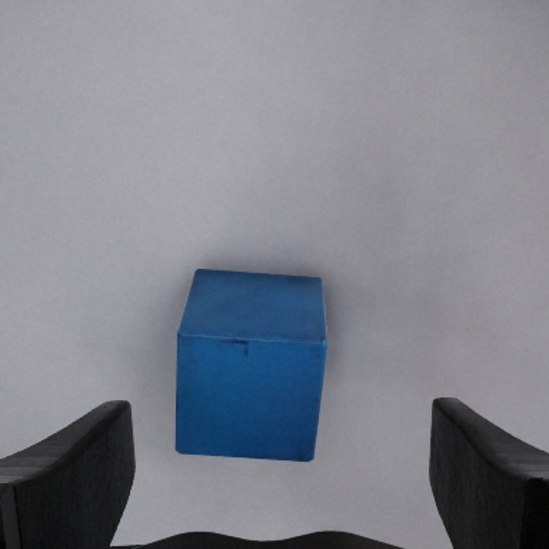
gripper lateral delta to the blue cube = left by 0.3 in
the surface at <405, 259> offset above or below gripper aim (wrist camera) = up by 0.9 in
the surface at <402, 412> from gripper fingertips = 5.1 in
fingertip-to-surface at <405, 259> lateral offset = right by 1.8 in
gripper approach distance the blue cube = 2.2 in
lateral gap from the gripper to the surface at <372, 258> = right by 1.3 in
